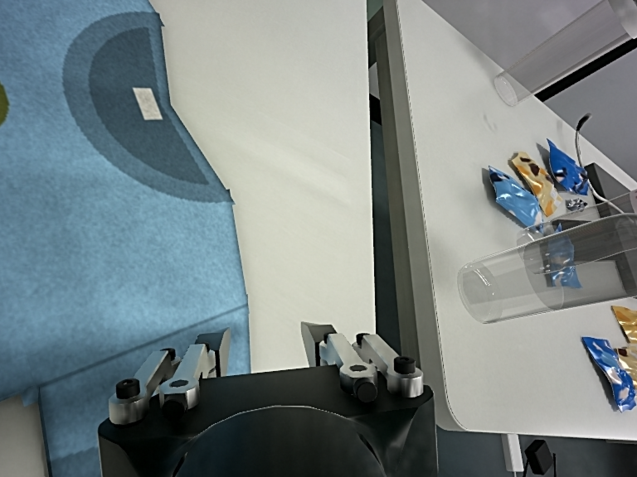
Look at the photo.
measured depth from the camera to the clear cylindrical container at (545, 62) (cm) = 60
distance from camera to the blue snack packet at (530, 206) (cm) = 53
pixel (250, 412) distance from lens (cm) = 8
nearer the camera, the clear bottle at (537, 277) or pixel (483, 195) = clear bottle at (537, 277)
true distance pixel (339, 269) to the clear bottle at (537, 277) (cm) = 17
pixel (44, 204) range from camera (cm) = 20
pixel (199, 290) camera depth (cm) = 23
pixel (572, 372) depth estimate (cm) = 48
